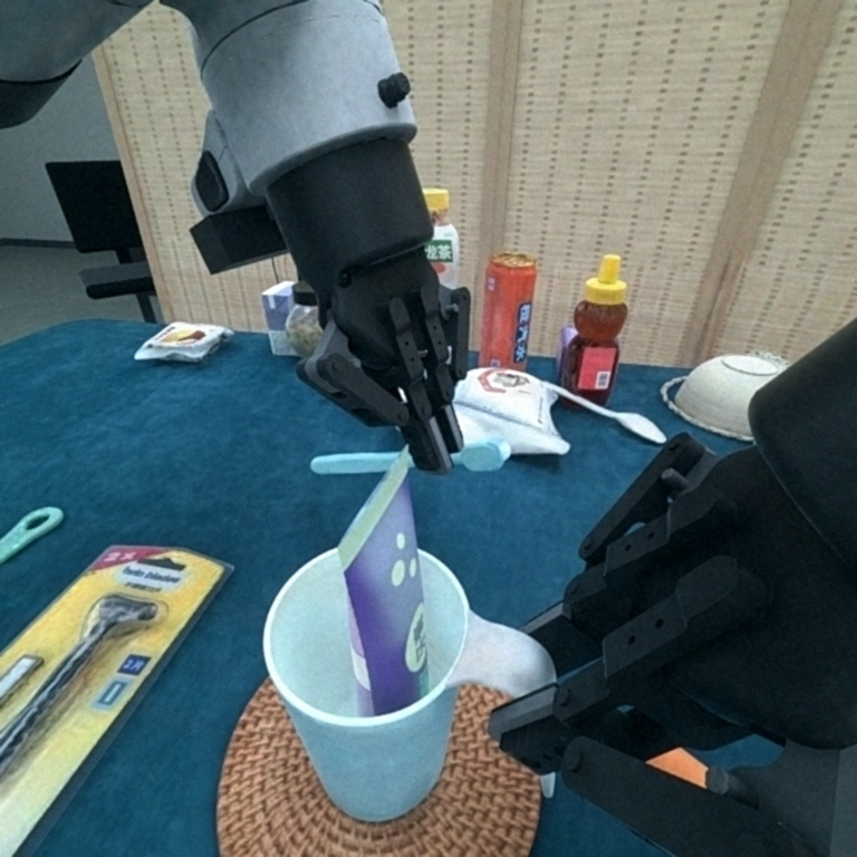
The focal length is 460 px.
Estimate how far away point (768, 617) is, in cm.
9.6
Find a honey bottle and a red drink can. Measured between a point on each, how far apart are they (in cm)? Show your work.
Honey bottle: at (590, 373), depth ≈ 50.5 cm
Red drink can: at (502, 339), depth ≈ 54.3 cm
Offset in the image plane ≈ 10.0 cm
Depth offset = 54.3 − 50.5 = 3.8 cm
Straight-line distance = √(offset in the image plane² + depth offset²) = √(10.0² + 3.8²) = 10.7 cm
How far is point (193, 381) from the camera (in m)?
0.60
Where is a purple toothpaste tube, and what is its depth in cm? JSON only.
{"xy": [381, 596], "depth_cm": 14.6}
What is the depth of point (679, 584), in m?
0.11
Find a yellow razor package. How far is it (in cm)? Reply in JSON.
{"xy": [93, 673], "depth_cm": 26.5}
